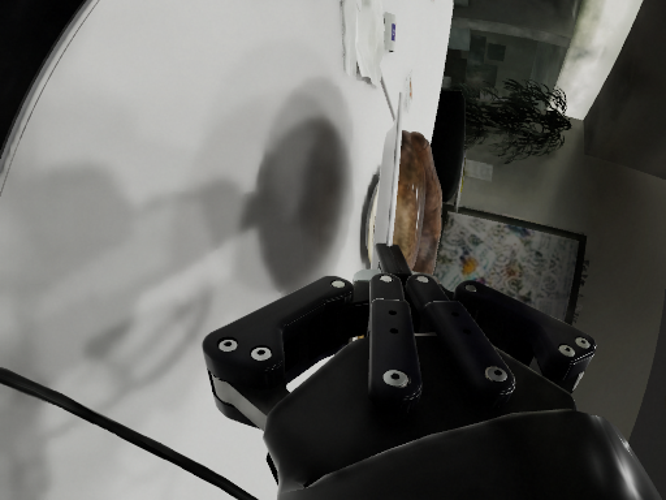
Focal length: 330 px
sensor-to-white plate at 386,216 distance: 17.2 centimeters.
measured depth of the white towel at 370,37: 30.0 centimeters.
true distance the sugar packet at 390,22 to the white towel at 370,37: 7.2 centimeters.
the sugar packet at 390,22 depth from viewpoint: 33.7 centimeters.
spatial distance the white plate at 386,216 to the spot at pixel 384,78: 28.6 centimeters.
